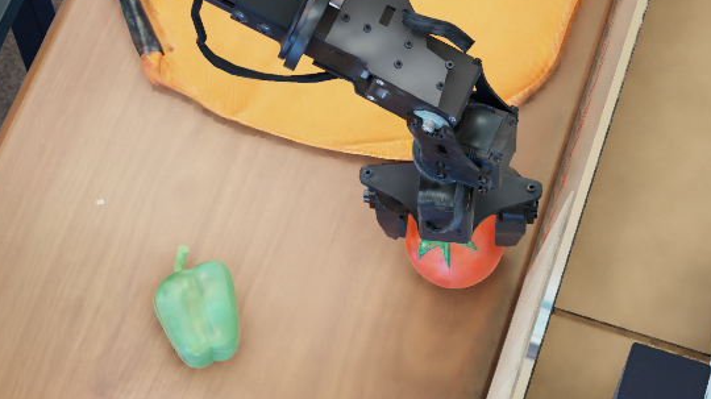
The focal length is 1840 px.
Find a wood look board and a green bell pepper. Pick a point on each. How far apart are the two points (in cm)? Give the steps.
Wood look board: at (541, 269), depth ≈ 99.6 cm
Green bell pepper: at (187, 294), depth ≈ 106.5 cm
Gap in the image plane ≈ 19.9 cm
Depth gap = 106.5 − 99.6 = 6.9 cm
Total distance = √(gap in the image plane² + depth gap²) = √(19.9² + 6.9²) = 21.1 cm
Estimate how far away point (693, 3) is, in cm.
108.7
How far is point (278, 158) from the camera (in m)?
1.149
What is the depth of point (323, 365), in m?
1.091
